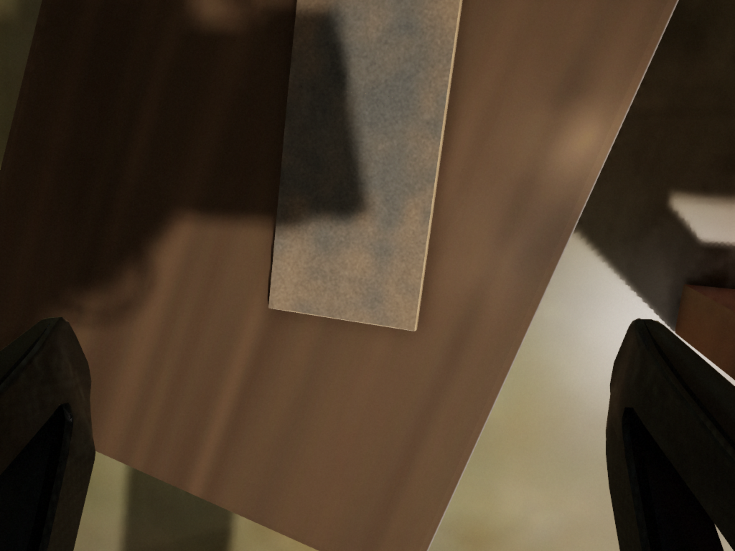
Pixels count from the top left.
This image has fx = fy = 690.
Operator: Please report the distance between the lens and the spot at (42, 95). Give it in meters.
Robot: 0.293 m
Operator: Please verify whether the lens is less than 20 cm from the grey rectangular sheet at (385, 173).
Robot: no
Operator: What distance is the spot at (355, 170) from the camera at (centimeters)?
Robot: 27.3 cm
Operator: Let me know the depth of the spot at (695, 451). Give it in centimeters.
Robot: 7.6 cm
